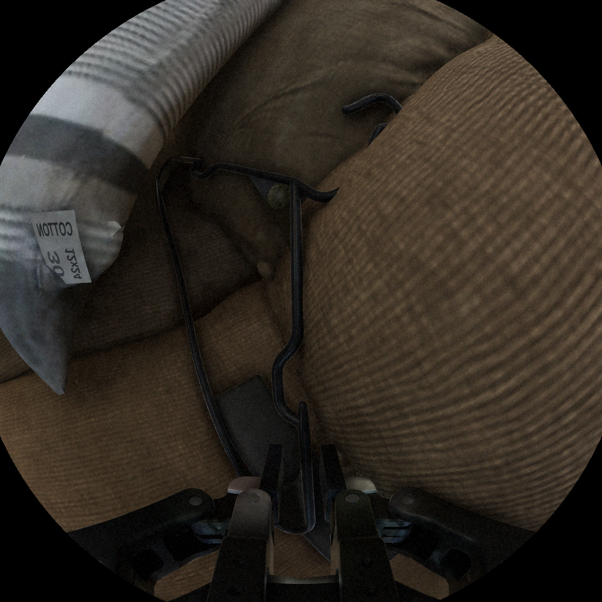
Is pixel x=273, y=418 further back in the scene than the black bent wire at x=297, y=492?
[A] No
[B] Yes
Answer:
[B] Yes
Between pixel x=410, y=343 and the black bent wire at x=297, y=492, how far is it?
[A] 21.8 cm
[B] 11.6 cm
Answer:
[B] 11.6 cm
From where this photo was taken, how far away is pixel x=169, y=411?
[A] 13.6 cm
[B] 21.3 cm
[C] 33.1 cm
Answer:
[A] 13.6 cm
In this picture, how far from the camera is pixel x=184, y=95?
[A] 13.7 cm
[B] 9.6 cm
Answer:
[B] 9.6 cm
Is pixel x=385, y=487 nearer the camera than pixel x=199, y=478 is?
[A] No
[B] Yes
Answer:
[B] Yes
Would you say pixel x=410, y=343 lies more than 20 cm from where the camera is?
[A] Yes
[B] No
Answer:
[B] No
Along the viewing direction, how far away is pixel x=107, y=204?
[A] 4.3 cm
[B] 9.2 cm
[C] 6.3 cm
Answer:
[B] 9.2 cm
